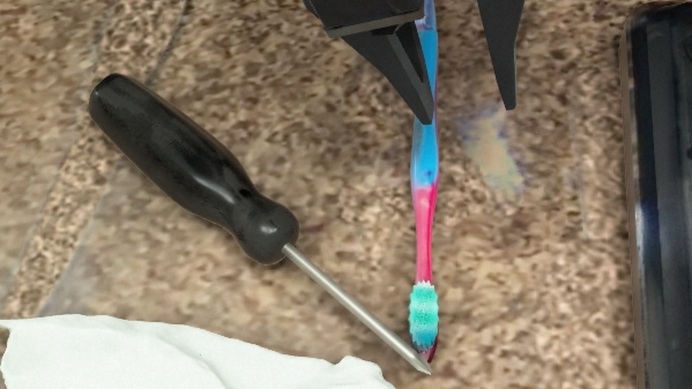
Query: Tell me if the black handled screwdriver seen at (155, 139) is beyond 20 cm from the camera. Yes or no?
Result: Yes.
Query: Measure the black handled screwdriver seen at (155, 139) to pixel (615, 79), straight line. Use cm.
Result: 20.1 cm.
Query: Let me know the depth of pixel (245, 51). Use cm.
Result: 47.8 cm.
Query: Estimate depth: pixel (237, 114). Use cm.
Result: 46.4 cm.
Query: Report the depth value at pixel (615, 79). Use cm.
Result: 45.7 cm.
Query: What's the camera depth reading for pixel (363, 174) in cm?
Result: 44.6 cm.
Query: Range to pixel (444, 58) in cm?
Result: 46.8 cm.
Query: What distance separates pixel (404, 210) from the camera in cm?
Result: 43.7 cm.
